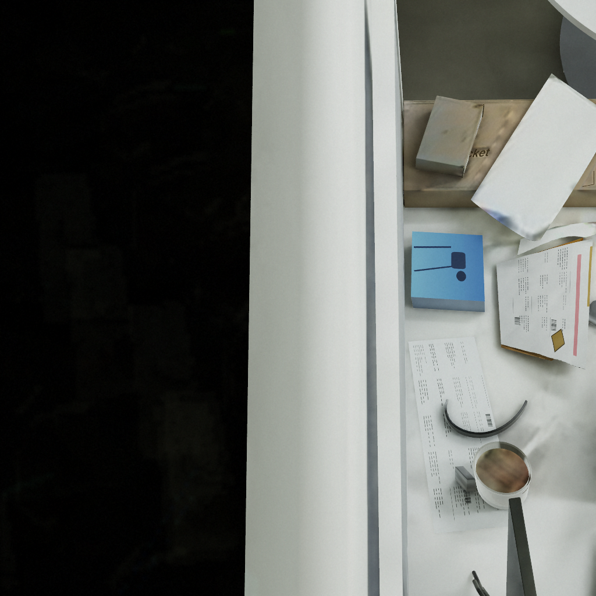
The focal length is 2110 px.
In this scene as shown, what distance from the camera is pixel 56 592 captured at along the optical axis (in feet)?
14.466

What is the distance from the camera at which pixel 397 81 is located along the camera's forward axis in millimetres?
3654

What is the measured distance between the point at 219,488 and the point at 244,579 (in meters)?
0.206

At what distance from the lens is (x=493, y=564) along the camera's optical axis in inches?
142.20

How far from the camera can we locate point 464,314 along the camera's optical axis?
377.9cm

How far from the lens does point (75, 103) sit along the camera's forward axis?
4.818 m

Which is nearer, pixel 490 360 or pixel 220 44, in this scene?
pixel 490 360

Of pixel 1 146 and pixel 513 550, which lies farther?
pixel 1 146

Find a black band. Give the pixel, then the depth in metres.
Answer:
[511, 421], 3.677 metres

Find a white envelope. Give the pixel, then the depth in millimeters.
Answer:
(553, 157), 3769 millimeters

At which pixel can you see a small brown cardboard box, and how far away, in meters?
(453, 115), 3.776 meters

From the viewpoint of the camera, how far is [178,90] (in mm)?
4811

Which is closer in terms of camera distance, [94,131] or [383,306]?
[383,306]

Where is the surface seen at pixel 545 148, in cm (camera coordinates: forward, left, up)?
(377.4, -44.4, 26.9)

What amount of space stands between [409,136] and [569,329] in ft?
1.509

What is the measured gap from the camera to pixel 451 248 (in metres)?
3.774

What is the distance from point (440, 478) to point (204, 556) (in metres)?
0.895

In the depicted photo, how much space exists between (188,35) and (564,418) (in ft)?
5.234

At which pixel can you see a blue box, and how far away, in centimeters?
(436, 257), 376.9 centimeters

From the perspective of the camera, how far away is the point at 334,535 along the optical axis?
2199 millimetres

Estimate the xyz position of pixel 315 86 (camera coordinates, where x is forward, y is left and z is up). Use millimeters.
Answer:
(2016, -16, 203)
